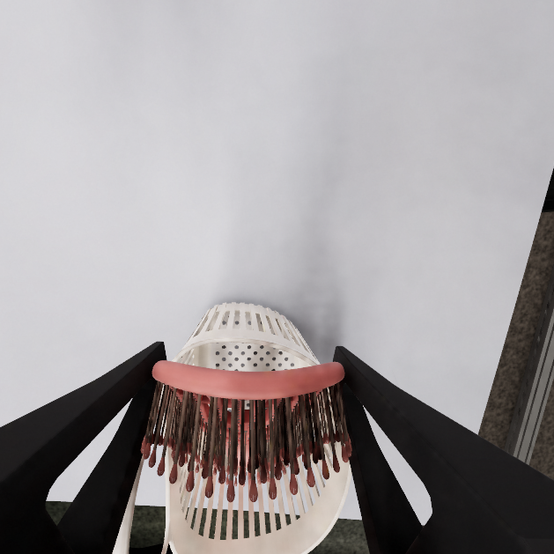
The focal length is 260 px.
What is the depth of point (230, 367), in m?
0.252
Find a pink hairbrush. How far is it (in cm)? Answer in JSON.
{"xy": [280, 417], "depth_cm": 11.4}
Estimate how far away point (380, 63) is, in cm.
22.3
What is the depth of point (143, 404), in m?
0.095
